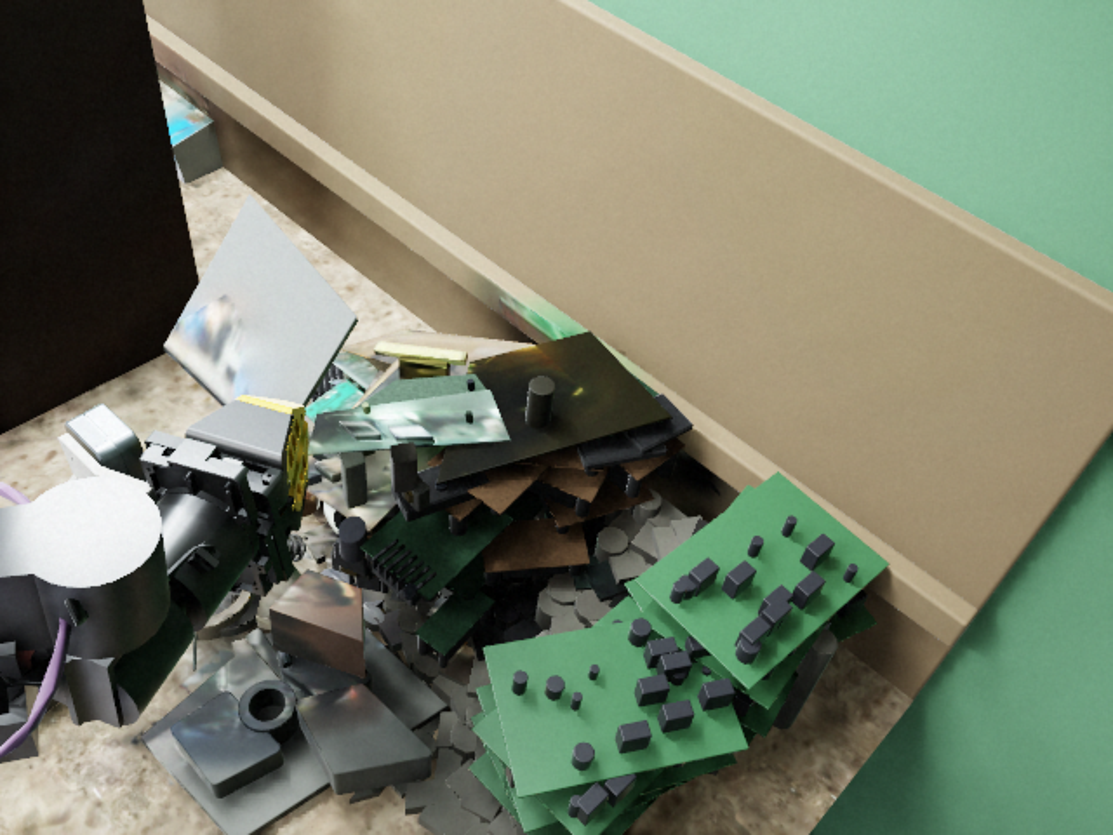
### How far into the scene is the dark board at column 602, row 399, counting from the camera? [cm] Format: JSON
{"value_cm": 85.7}

### The brown block at column 303, row 616: how wide? [cm] Format: JSON
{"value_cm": 7.1}

### how far is the green board at column 426, row 421 from the brown block at column 303, row 616 in real life
[cm] Format: JSON
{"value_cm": 17.1}

